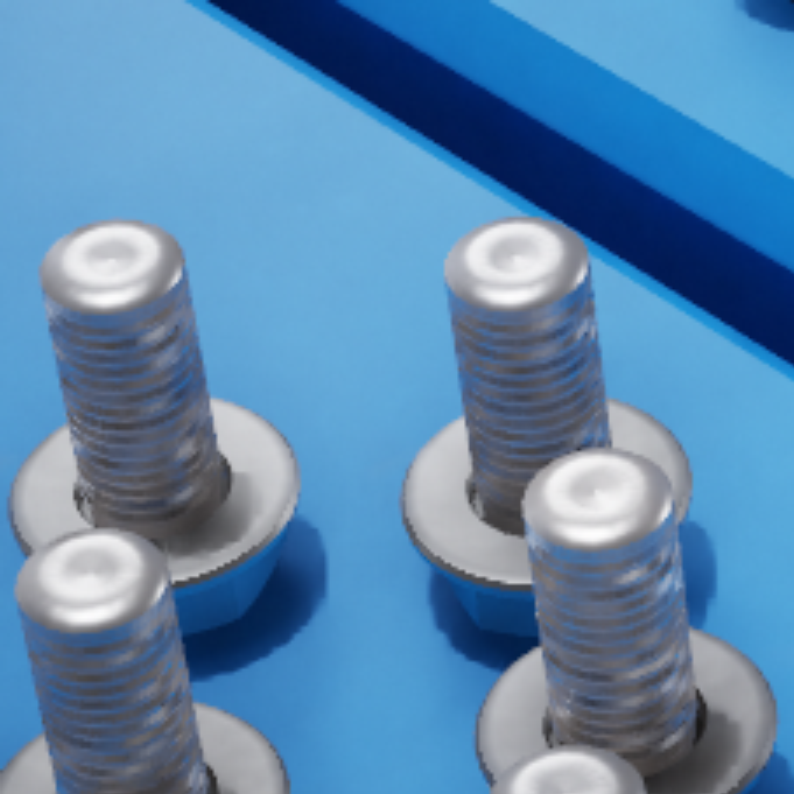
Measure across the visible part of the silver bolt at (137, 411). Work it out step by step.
True size ≈ 3.8 cm
Endpoints: (103, 220), (161, 538)
Size in pixels = √((161 − 103)² + (538 − 220)²) = 323 px
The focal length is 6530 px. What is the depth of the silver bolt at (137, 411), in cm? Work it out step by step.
Distance from the camera = focal length × true size / size in pixels = 6530 × 3.8 / 323 = 76.8 cm
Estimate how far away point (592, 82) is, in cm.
81.1
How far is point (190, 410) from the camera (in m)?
0.727
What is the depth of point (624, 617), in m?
0.689
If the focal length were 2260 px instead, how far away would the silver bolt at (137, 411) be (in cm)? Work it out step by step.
Distance from the camera = focal length × true size / size in pixels = 2260 × 3.8 / 323 = 26.6 cm
